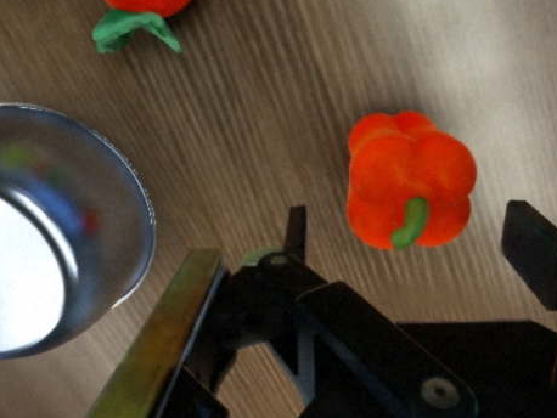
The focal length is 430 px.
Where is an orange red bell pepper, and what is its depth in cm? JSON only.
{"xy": [398, 167], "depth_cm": 14.3}
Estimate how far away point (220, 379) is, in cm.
10.9
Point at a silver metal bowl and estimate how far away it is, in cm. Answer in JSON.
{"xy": [46, 202], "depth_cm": 16.3}
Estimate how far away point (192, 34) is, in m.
0.185
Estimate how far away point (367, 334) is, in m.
0.082
